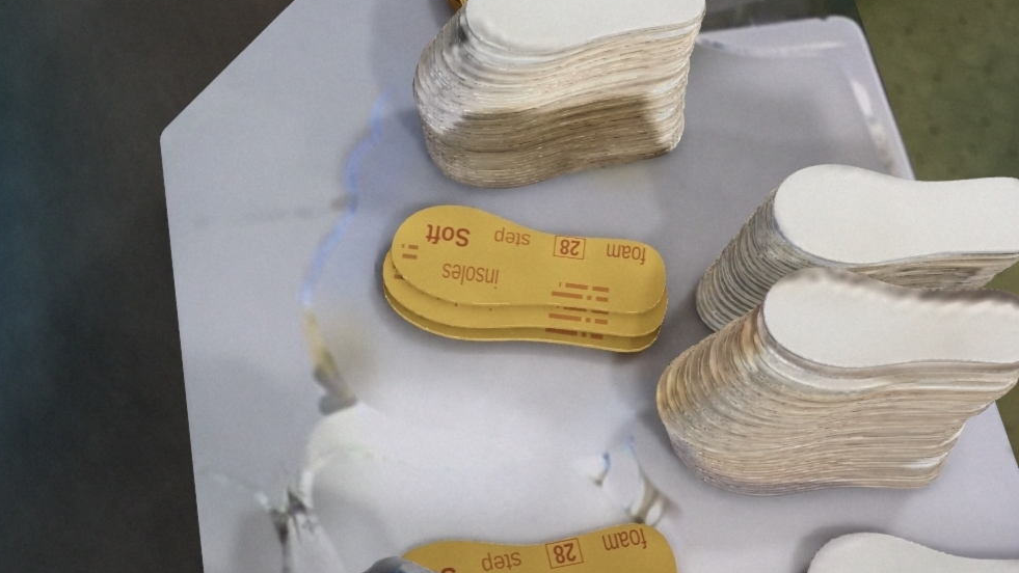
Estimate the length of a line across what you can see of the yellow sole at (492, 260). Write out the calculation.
Real size ≈ 19.8 cm
Edge pixels: (392, 240), (661, 295)
Size in pixels = √((661 − 392)² + (295 − 240)²) = 275 px
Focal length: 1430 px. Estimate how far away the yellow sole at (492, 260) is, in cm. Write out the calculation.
Distance = focal length × real size / size in pixels = 1430 × 19.8 / 275 = 103.0 cm
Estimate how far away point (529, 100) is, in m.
0.986
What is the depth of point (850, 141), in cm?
109.8
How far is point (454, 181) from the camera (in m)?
1.102
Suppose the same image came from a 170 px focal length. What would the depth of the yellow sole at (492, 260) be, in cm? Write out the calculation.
Distance = focal length × real size / size in pixels = 170 × 19.8 / 275 = 12.2 cm
